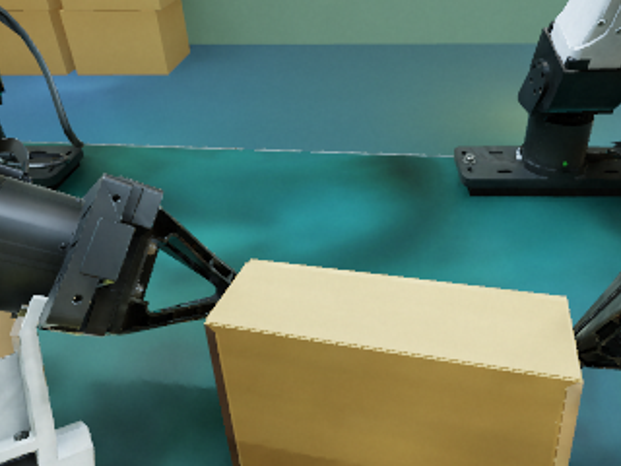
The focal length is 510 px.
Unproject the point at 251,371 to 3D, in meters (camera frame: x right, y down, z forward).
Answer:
(-0.025, 0.063, 0.264)

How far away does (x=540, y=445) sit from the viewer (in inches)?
8.99

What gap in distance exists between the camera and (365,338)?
9.25 inches

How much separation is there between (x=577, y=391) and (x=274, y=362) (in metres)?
0.13

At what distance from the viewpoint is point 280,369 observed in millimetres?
256

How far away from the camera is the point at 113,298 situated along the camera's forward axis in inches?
10.00

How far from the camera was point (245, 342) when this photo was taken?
254 millimetres

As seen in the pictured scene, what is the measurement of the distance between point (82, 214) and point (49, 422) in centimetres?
8.6

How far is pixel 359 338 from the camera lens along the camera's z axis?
235 millimetres

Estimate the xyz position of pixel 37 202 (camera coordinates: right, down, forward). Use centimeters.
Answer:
(-11.8, -1.7, 24.1)

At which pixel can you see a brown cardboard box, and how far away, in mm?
(474,393), 224 mm

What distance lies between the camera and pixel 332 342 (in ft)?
0.78

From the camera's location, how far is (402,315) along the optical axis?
0.24m
